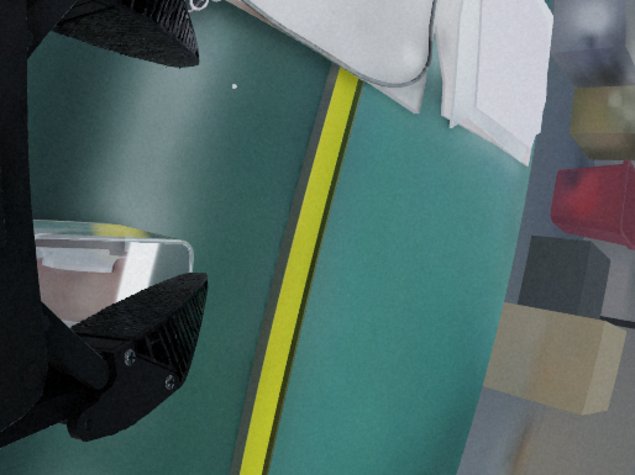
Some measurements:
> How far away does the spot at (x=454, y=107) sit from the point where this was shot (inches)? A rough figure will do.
roughly 21 inches
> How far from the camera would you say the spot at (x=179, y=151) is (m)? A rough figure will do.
roughly 0.37 meters
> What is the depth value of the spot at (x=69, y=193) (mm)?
roughly 316 millimeters
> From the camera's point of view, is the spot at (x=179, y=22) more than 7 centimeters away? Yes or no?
yes
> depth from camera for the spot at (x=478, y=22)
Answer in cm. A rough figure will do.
roughly 57 centimeters
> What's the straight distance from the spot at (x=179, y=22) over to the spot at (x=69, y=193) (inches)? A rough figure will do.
roughly 8 inches
